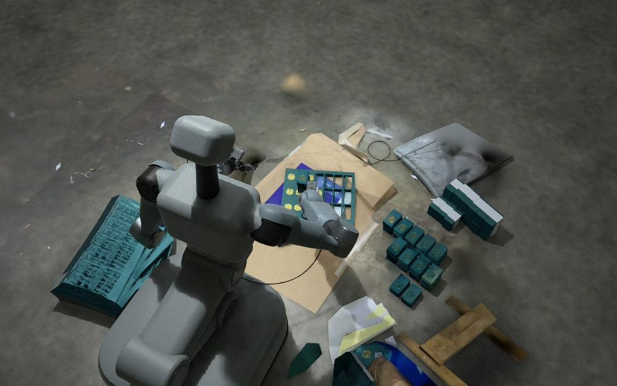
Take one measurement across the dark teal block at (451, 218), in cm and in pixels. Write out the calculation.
Physical size: about 10.8 cm
Edge pixels: (443, 227), (460, 211)
Apparent size = sqrt((460 - 443)^2 + (227 - 211)^2) = 23 px
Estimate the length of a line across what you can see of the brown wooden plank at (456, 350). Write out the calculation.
Physical size: about 35.6 cm
Edge pixels: (432, 372), (494, 316)
Apparent size = sqrt((494 - 432)^2 + (372 - 316)^2) = 84 px
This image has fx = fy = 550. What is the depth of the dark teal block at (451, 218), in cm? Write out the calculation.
Depth = focal length * physical size / apparent size = 550 * 10.8 / 23 = 258.3 cm
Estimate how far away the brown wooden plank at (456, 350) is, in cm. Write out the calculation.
Depth = focal length * physical size / apparent size = 550 * 35.6 / 84 = 233.1 cm
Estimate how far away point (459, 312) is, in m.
2.326
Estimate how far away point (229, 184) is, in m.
1.741
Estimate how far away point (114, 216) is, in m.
2.448
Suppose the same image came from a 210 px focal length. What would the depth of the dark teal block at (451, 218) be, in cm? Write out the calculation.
Depth = focal length * physical size / apparent size = 210 * 10.8 / 23 = 98.6 cm
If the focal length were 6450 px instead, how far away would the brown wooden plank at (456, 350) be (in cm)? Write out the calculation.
Depth = focal length * physical size / apparent size = 6450 * 35.6 / 84 = 2733.6 cm
